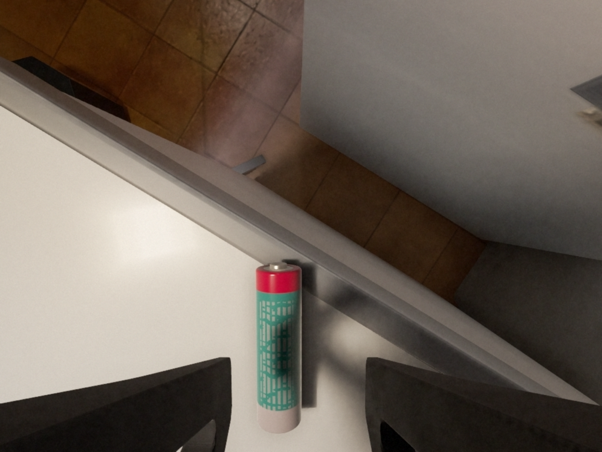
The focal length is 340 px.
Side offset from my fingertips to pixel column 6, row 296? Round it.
Left: 10 cm

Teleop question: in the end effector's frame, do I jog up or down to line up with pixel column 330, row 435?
Down

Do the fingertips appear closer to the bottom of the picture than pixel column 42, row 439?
No

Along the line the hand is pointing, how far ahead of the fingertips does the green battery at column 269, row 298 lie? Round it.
2 cm

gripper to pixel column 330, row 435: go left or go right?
Right

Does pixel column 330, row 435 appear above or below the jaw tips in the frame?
Below

